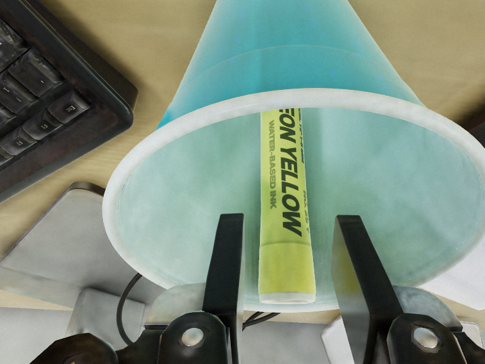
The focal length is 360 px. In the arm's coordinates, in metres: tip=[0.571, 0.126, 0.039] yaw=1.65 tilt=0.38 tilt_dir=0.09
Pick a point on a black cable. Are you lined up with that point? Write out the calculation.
Black cable: pixel (120, 309)
Going straight down, the gripper lands at: (284, 171)
Error right in the image ≈ -0.126 m
Error up in the image ≈ -0.212 m
Image right, in the arm's axes = (cos(yaw), sin(yaw)) = (cos(1.65), sin(1.65)) = (-0.079, 0.997)
Image up, in the arm's axes = (-sin(yaw), cos(yaw)) = (-0.997, -0.079)
Move = error right × image right + error up × image up = -0.126 × (-0.079, 0.997) + (-0.212) × (-0.997, -0.079) = (0.221, -0.109) m
Goal = tip + move = (0.571, 0.126) + (0.221, -0.109) = (0.792, 0.017) m
Length of the move = √(0.221² + (-0.109)²) = 0.246 m
Lined up (within 0.02 m)? 0.246 ≥ 0.02, so no
